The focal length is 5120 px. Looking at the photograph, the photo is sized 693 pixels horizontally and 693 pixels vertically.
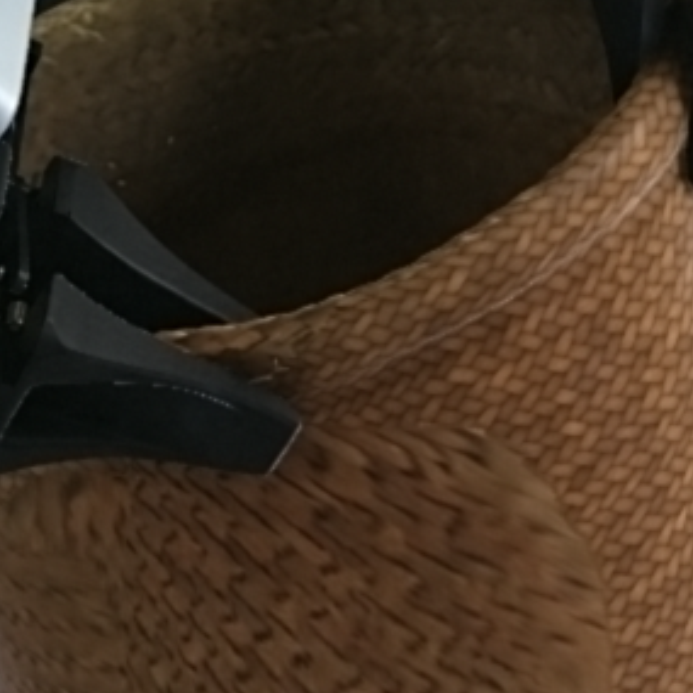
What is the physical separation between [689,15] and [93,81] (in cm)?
20.8

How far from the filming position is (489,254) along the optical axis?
119.1 centimetres

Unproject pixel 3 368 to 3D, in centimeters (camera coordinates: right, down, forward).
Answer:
(-7.8, 0.5, 116.7)

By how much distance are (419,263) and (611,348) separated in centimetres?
6.4

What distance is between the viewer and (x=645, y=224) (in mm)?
1231

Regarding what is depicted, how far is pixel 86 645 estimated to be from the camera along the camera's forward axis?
1270 mm

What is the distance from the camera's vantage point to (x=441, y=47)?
1.406 m

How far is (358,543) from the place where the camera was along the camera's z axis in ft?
4.055

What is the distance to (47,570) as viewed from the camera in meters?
1.260

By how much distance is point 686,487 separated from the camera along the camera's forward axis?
1.264 m

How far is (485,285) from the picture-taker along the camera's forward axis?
1.193 meters

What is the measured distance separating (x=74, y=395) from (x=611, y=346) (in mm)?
134

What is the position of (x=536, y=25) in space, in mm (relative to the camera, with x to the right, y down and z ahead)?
(51, -87, 1384)

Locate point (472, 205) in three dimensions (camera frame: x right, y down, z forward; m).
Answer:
(0.035, -0.039, 1.417)

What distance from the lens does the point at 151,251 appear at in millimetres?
1200
